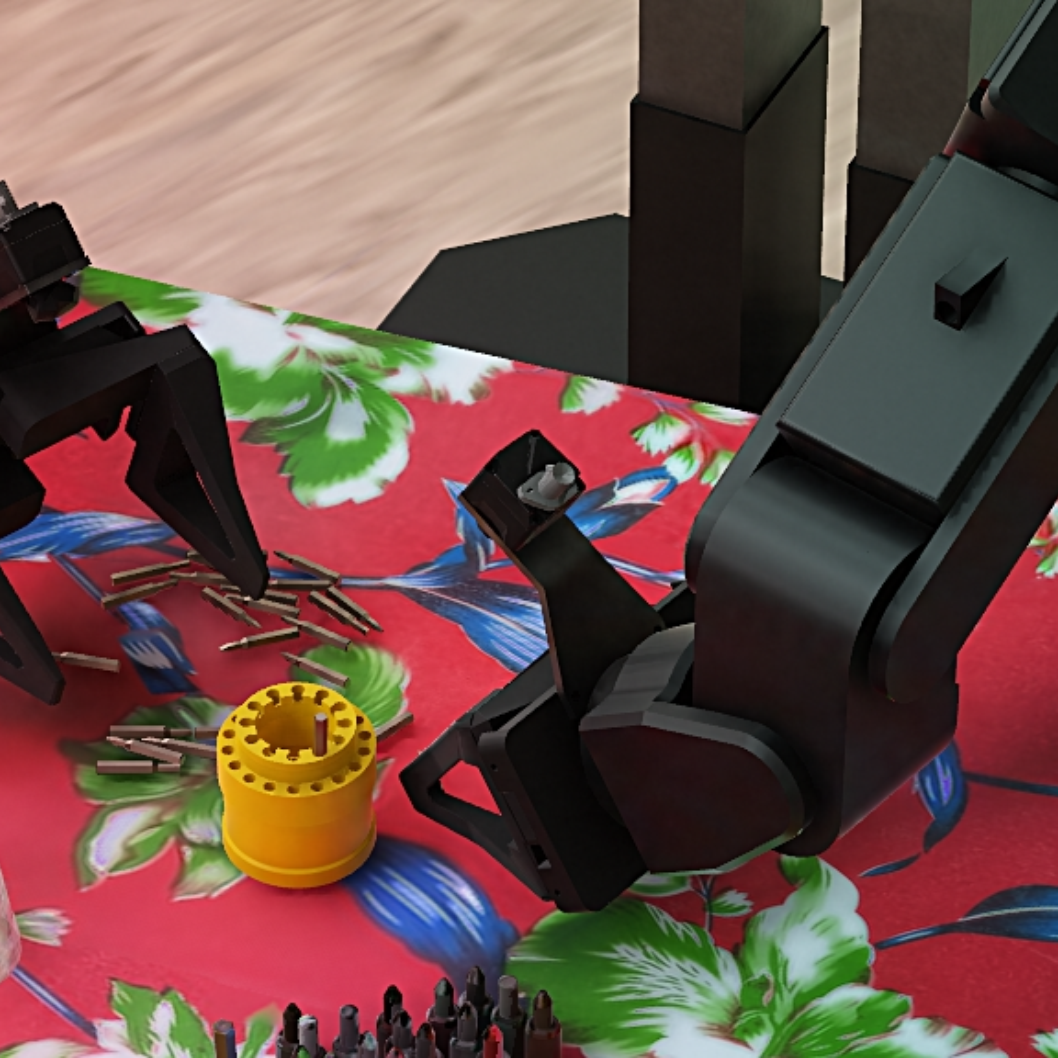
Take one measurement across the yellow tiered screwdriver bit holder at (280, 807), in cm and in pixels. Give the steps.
Physical span ≈ 6.5 cm
Opposite edges: (296, 683), (296, 889)
Span in pixels = 889 − 683 = 206 px
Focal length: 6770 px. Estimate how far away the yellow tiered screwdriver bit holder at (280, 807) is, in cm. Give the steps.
Depth = focal length × physical span / span in pixels = 6770 × 6.5 / 206 = 213.6 cm
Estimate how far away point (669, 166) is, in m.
2.682
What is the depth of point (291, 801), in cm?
212.4
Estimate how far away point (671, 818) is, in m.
2.045
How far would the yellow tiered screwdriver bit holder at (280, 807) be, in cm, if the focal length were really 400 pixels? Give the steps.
Depth = focal length × physical span / span in pixels = 400 × 6.5 / 206 = 12.6 cm
